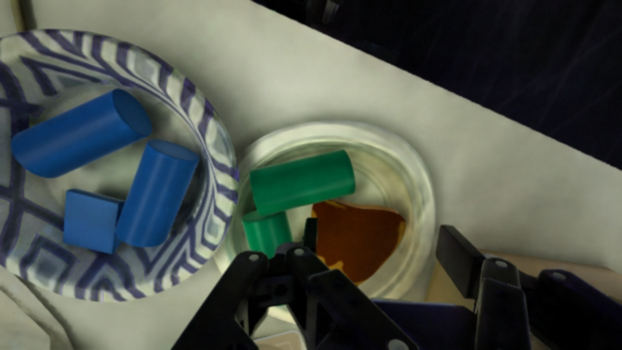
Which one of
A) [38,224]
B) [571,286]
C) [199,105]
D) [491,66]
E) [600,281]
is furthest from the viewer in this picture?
[491,66]

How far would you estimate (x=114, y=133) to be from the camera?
5.68 inches

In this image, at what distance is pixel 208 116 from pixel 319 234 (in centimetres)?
10.2

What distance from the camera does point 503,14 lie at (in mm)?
850

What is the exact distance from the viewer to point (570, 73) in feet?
2.965

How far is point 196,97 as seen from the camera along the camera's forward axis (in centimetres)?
13.6

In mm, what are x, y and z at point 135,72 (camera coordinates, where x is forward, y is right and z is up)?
(131, -85, 50)

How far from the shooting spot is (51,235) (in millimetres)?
167

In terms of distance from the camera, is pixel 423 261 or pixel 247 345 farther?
pixel 423 261

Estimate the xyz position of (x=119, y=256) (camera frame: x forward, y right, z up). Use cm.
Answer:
(17.7, -12.6, -5.3)

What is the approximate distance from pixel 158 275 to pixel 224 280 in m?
0.093

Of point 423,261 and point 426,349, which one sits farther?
point 423,261

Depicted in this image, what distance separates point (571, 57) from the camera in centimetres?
89.1

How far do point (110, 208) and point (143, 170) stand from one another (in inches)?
1.46

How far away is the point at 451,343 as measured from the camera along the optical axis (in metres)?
0.076

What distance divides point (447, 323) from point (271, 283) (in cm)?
6.4

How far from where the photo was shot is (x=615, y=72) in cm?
90.8
